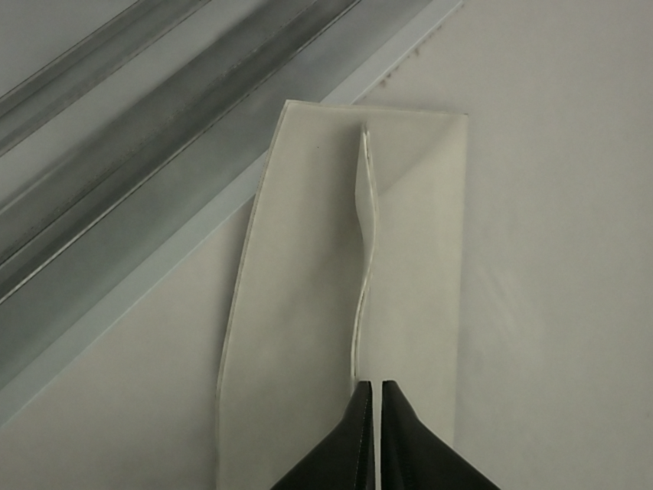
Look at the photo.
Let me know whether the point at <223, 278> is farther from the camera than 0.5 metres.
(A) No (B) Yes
A
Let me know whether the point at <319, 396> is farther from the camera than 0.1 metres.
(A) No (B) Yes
B
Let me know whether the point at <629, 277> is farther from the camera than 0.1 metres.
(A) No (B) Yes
B
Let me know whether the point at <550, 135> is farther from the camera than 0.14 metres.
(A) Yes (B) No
A
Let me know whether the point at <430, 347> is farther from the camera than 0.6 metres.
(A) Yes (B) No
B
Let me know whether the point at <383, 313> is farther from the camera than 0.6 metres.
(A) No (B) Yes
A
